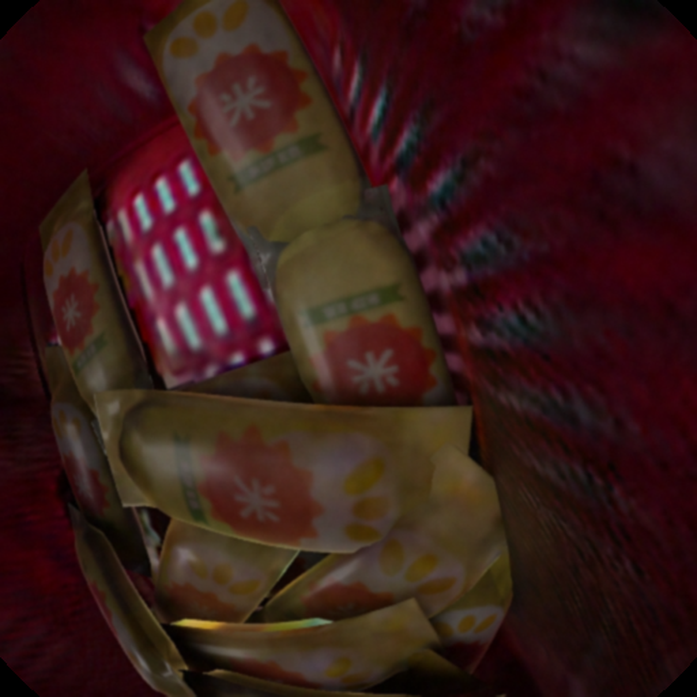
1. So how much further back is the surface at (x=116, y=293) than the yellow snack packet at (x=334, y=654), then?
about 1.2 inches
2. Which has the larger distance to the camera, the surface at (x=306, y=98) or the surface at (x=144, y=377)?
the surface at (x=144, y=377)
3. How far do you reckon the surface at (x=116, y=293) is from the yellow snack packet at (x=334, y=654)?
about 5.3 inches
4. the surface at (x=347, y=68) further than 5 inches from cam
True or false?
false
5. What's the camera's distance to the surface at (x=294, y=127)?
about 2.6 inches
